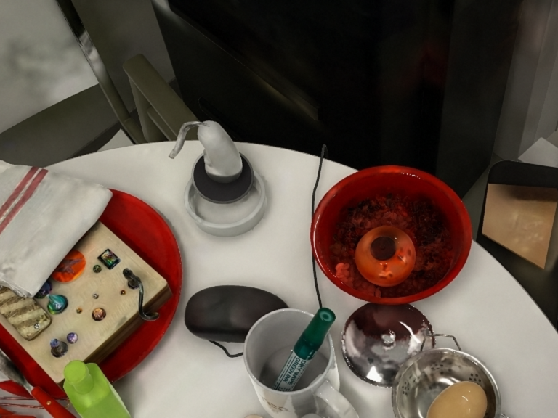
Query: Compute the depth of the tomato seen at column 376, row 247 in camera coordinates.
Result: ~84.0 centimetres
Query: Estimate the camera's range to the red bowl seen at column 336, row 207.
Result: ~89.7 centimetres
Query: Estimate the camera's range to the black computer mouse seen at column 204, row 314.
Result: ~85.1 centimetres
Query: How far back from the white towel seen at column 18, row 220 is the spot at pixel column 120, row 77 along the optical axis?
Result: ~91.7 centimetres
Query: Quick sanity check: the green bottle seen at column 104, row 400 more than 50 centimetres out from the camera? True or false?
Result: True
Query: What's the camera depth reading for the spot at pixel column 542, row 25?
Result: ~142.5 centimetres
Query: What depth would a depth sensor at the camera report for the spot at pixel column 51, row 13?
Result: ~131.8 centimetres
